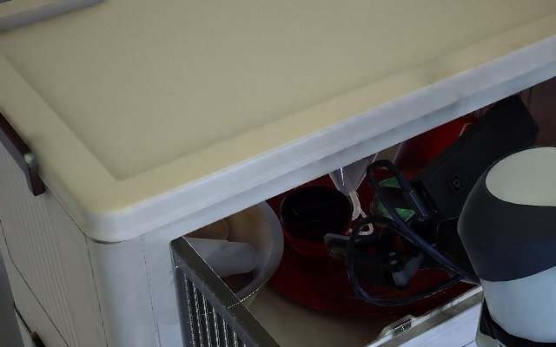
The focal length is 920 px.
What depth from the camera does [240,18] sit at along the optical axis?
0.702 meters

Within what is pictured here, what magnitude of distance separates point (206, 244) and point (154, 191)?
302mm

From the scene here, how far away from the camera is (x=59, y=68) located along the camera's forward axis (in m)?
0.650

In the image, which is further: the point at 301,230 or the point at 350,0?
the point at 301,230

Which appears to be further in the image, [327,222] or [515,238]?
[327,222]

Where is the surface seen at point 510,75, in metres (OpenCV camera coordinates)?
(0.160, -0.068, 0.634)

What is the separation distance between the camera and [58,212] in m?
0.562

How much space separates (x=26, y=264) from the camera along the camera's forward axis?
2.376ft

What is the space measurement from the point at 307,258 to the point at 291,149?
0.338 m

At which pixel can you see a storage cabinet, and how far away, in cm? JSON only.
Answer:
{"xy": [27, 334], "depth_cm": 83.2}

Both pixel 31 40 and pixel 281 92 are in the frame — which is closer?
pixel 281 92

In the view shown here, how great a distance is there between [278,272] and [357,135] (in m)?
0.300

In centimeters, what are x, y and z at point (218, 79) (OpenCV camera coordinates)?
(-4.1, -6.5, 63.0)

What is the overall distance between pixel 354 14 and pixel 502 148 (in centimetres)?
15.1

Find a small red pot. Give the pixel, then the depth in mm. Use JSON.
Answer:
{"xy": [318, 246], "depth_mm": 850}

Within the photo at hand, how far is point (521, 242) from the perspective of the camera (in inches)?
20.14

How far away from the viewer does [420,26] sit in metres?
0.684

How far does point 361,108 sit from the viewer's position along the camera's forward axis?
0.574m

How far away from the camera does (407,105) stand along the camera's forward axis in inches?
23.24
